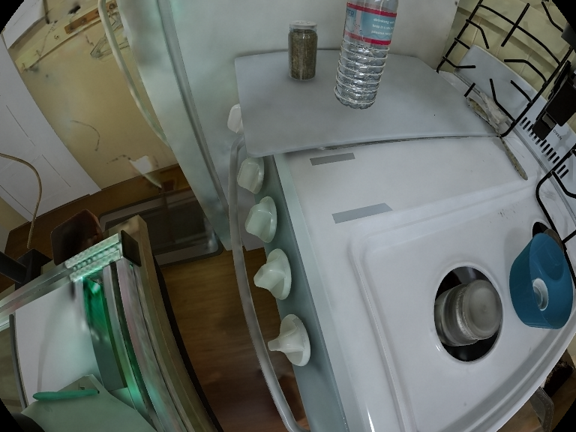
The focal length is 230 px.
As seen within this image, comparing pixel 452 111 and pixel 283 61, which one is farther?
pixel 283 61

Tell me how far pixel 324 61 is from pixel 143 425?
1.855ft

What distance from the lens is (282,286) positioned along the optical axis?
0.219 m

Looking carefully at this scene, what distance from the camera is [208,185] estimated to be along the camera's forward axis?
66.1 centimetres

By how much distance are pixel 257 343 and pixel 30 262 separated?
420 mm

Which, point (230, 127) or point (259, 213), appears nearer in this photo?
point (259, 213)

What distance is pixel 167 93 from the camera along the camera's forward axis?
1.267ft

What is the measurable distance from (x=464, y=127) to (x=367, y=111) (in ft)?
0.565

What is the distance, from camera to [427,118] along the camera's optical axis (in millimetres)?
277

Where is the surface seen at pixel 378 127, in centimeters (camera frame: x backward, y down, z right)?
(-25.8, -10.8, 11.0)

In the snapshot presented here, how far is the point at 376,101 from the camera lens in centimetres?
29.0

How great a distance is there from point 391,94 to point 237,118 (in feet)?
0.826

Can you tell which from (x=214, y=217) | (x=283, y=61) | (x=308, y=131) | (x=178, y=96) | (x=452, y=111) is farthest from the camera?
(x=214, y=217)

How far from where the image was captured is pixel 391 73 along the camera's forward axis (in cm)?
35.1

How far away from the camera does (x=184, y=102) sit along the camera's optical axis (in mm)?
421

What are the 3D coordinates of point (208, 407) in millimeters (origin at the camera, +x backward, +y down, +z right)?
(-252, 283, -117)

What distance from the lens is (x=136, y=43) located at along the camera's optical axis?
0.274 m
